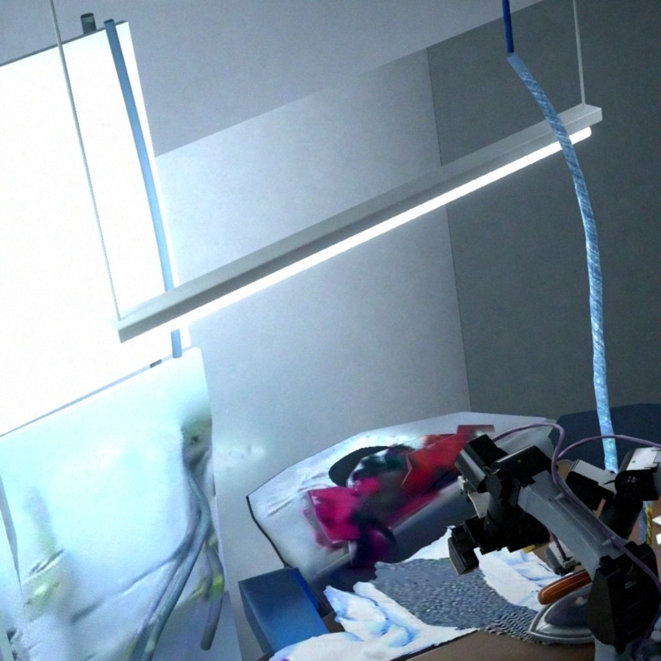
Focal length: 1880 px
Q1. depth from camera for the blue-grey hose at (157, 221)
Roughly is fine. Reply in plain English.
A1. Maybe 3.2 m.

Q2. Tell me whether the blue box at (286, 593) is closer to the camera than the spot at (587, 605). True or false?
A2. false

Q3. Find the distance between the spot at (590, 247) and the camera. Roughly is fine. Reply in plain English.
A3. I'd estimate 3.3 m.

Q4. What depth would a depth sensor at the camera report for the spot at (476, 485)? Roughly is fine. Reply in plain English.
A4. Roughly 2.8 m.

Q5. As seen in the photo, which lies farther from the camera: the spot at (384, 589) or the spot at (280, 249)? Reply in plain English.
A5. The spot at (384, 589) is deeper.

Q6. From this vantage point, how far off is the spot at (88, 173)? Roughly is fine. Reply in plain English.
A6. 2.7 m from the camera.

